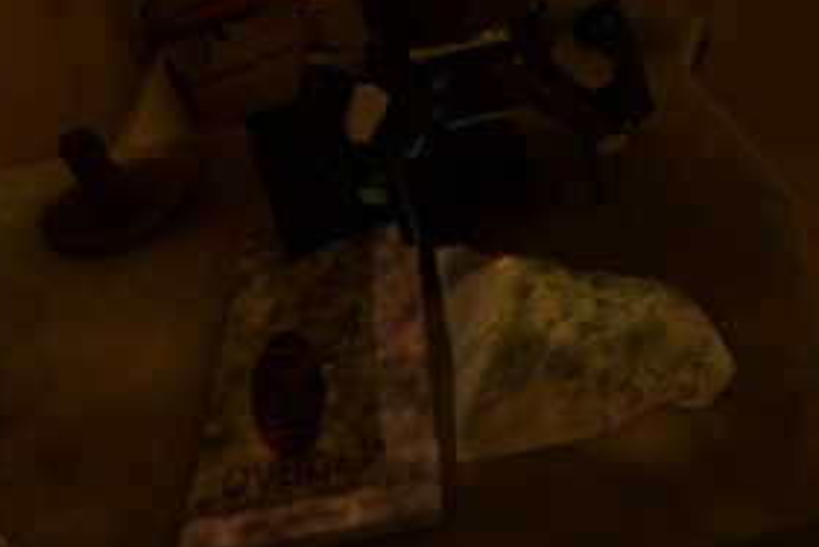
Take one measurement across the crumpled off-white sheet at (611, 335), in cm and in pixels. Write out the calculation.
Actual size ≈ 12.6 cm
Endpoints: (453, 353), (710, 325)
Size in pixels = sqrt((710 - 453)^2 + (353 - 325)^2) = 259 px
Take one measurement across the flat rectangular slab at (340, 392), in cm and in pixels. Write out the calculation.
Actual size ≈ 11.4 cm
Endpoints: (210, 405), (432, 383)
Size in pixels = sqrt((432 - 210)^2 + (405 - 383)^2) = 223 px
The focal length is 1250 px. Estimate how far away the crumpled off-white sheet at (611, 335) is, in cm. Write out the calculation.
Distance from the camera = focal length * actual size / size in pixels = 1250 * 12.6 / 259 = 60.8 cm
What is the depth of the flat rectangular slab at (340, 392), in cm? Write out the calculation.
Distance from the camera = focal length * actual size / size in pixels = 1250 * 11.4 / 223 = 63.9 cm
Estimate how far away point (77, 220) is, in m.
0.786
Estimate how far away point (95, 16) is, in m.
1.884
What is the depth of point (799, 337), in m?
0.584
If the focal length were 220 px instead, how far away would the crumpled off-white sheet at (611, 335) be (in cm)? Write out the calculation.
Distance from the camera = focal length * actual size / size in pixels = 220 * 12.6 / 259 = 10.7 cm
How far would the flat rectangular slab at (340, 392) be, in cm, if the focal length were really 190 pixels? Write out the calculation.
Distance from the camera = focal length * actual size / size in pixels = 190 * 11.4 / 223 = 9.7 cm
